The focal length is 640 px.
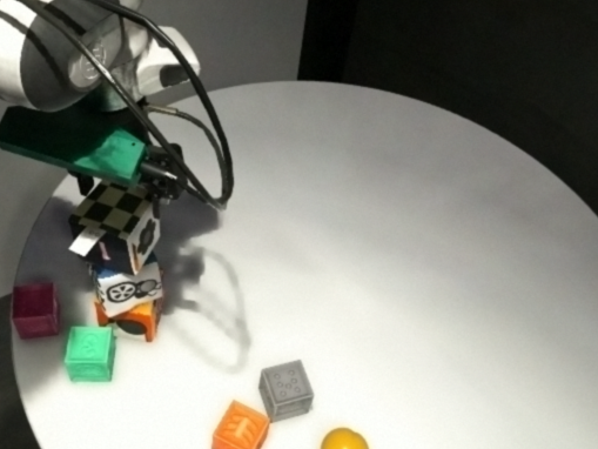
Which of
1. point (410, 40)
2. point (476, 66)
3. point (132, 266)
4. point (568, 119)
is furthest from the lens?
point (410, 40)

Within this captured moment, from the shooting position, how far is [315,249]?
1043 mm

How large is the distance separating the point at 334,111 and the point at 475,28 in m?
0.404

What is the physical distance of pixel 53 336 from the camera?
880 mm

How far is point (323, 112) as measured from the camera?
1.279 metres

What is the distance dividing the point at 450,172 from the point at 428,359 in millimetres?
411

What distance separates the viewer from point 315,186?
1139 mm

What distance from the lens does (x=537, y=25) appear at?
1.295 metres

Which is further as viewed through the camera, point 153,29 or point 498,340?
point 498,340

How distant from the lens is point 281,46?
1.702 m

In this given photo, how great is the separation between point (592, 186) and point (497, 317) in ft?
1.559

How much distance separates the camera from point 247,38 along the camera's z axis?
1613 millimetres

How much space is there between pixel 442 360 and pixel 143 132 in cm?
55.4

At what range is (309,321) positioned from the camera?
37.43 inches

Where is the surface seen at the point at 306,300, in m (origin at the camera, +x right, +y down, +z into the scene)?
(0.011, 0.116, 0.975)

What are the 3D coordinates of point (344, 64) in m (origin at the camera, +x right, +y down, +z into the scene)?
(0.135, -0.474, 1.909)
